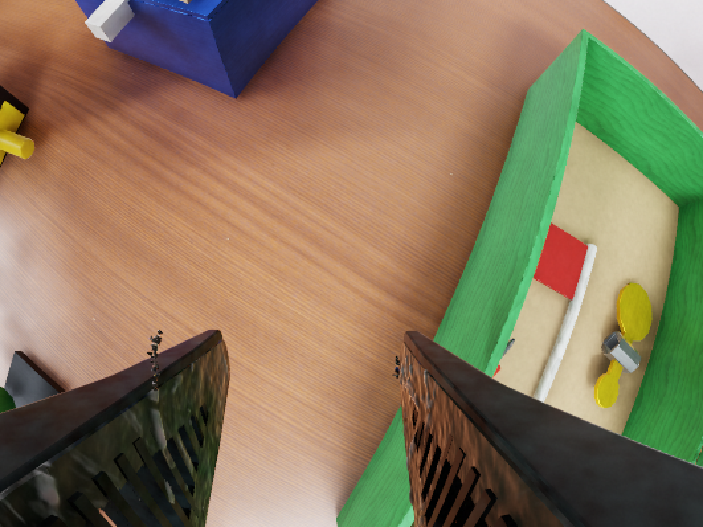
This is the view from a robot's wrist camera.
camera-to-spot at <281, 211> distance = 22.5 centimeters
farther from viewpoint the spot at <616, 523> vs the yellow paddle located at <637, 325> = the yellow paddle located at <637, 325>
range the blue box located at <262, 19> to the yellow handle located at <5, 142> = 21.6 centimeters
